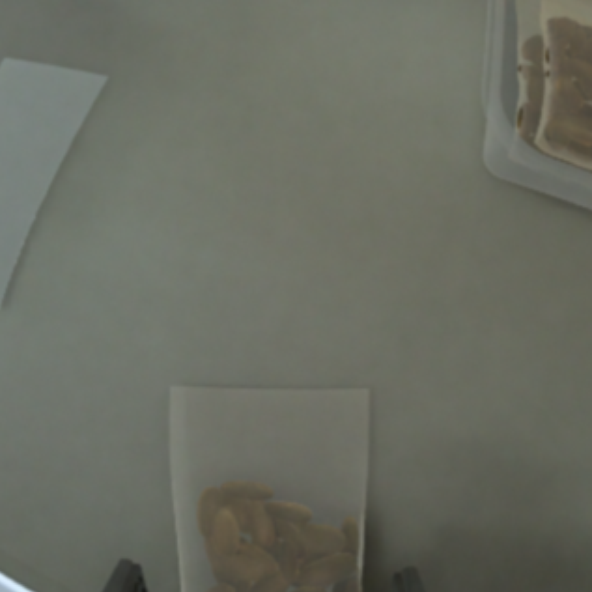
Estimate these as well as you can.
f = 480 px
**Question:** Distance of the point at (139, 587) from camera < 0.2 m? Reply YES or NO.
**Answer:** YES.

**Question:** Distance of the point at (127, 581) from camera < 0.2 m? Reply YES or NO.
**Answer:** YES.

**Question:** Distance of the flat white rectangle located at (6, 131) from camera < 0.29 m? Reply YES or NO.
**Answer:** YES.

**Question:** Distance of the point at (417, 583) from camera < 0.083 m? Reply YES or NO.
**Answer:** NO.

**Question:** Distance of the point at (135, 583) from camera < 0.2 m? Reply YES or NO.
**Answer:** YES.

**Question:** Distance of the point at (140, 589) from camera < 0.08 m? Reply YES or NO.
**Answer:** NO.

